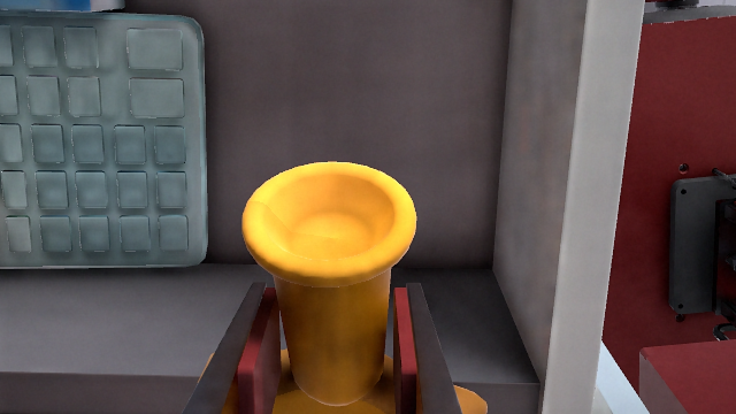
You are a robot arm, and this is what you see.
Please estimate how far the spot at 21,96 lies from the spot at 192,33. Measure in cm.
Answer: The distance from the spot at 21,96 to the spot at 192,33 is 7.9 centimeters.
I'd like to know which is nearer the camera: the spot at 498,199 or the spot at 547,239.
Answer: Weighing the spot at 498,199 against the spot at 547,239 for camera distance, the nearer is the spot at 547,239.
Is the spot at 192,33 or the spot at 299,220 the nearer one?
Answer: Out of the spot at 192,33 and the spot at 299,220, closest to the camera is the spot at 299,220.
closer one? the spot at 653,311 / the spot at 21,96
Answer: Checking the spot at 653,311 against the spot at 21,96, the one with less depth is the spot at 21,96.
Straight-line distance, the spot at 498,199 to the spot at 570,271? Measure in cm.
Answer: The spot at 498,199 and the spot at 570,271 are 11.1 centimeters apart.
